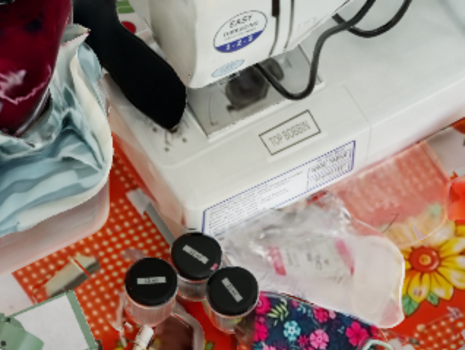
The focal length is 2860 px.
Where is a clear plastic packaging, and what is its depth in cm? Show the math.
Pixel: (326, 243)
Endpoints: (237, 221), (404, 275)
Span in the image = √((404 - 237)² + (275 - 221)²) = 176 px
Actual span ≈ 13.9 cm
Depth = focal length × actual span / span in the image = 2860 × 13.9 / 176 = 225.9 cm
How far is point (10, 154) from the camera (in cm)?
206.2
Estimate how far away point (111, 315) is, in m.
2.250
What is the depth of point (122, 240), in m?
2.281
